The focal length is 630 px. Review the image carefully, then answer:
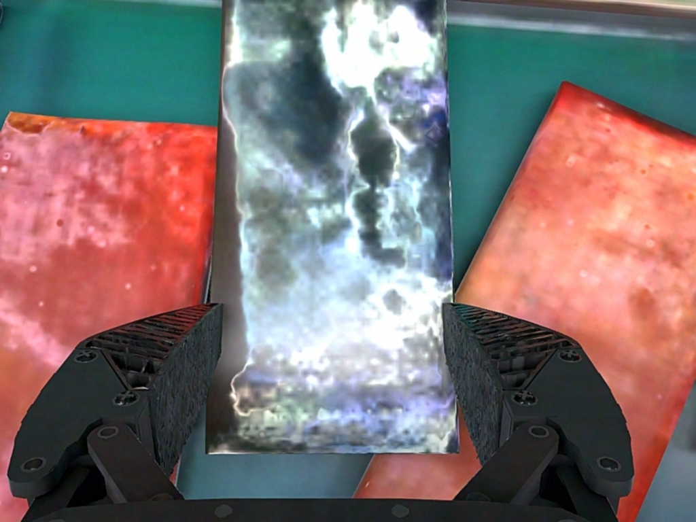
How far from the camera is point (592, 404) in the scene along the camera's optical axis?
13.4 centimetres

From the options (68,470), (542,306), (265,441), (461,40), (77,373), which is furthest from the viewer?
(461,40)

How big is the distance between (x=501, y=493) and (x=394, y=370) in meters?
0.092

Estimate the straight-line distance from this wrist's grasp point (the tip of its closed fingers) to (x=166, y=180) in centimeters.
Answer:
8.0

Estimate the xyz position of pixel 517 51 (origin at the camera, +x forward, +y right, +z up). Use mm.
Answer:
(267, 72, 89)

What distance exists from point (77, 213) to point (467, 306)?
5.74 inches

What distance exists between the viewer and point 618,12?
269 millimetres

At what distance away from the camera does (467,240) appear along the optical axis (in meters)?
0.251

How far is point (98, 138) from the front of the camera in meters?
0.241

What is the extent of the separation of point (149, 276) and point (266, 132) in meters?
0.068

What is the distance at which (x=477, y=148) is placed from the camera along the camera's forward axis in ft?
0.849

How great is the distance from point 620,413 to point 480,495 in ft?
0.140

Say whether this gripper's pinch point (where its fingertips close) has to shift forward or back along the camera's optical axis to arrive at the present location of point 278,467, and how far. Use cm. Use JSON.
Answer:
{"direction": "forward", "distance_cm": 2.1}

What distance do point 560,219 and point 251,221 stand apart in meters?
0.113

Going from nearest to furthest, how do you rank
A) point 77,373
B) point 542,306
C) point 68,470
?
point 68,470 < point 77,373 < point 542,306

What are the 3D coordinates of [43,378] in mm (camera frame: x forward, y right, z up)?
(222, -107, -41)

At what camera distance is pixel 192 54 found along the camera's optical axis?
0.876ft

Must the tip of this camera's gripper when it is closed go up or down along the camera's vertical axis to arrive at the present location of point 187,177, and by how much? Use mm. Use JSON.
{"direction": "up", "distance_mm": 47}

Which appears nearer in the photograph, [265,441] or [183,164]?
[265,441]

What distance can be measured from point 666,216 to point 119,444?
20.2 cm

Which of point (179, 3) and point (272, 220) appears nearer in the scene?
point (272, 220)

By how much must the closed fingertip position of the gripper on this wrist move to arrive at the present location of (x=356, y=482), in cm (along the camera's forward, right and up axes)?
(1.9, 0.8, -6.7)

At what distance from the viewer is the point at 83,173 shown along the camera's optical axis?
0.774 ft

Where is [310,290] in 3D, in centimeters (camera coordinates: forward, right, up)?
(20.4, -1.2, -1.0)

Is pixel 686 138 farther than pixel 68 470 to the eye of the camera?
Yes

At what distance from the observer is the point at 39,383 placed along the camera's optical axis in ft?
0.727

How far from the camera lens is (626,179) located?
0.235 meters
